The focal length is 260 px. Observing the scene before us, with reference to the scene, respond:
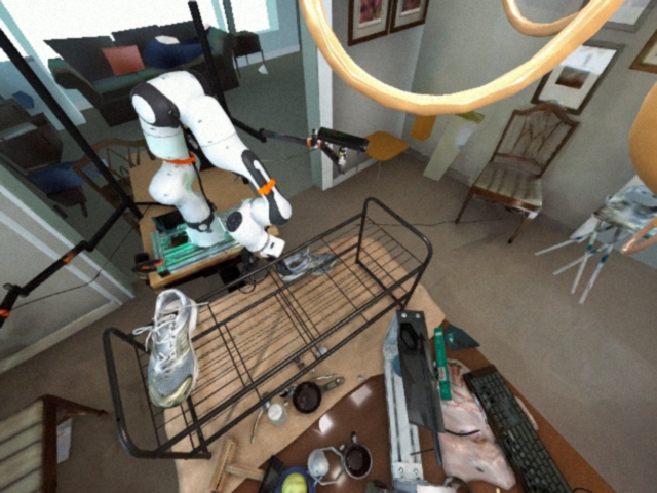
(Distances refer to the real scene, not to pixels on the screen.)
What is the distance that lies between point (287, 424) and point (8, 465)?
113.8cm

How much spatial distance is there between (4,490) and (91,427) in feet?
1.766

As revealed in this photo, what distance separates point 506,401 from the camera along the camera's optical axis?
828mm

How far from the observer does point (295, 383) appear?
0.887 meters

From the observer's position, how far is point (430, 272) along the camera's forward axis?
2.060 m

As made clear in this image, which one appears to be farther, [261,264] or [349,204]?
[349,204]

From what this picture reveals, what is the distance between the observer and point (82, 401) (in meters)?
1.543

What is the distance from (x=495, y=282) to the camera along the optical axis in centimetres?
199.2

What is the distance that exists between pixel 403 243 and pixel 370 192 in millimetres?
715

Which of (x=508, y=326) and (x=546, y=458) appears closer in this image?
(x=546, y=458)

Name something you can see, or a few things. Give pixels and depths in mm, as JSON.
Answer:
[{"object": "black keyboard", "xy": [503, 405], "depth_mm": 819}, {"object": "crumpled pink cloth", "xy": [467, 415], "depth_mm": 792}, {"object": "black metal shoe rack", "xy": [133, 453], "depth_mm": 469}, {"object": "wooden chair", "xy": [489, 183], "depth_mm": 2040}, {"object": "sneaker", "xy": [175, 383], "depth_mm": 558}]

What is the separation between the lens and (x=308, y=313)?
104.4 cm

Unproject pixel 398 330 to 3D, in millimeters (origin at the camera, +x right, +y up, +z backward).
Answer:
(191, -227, -713)

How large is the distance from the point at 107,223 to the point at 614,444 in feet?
9.071

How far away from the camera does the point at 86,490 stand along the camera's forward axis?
1.298 metres

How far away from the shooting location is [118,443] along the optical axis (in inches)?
55.68

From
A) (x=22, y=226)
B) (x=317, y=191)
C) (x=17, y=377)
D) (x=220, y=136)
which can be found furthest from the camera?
(x=317, y=191)

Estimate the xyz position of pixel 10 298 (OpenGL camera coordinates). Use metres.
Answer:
(-1.102, -0.180, -0.912)
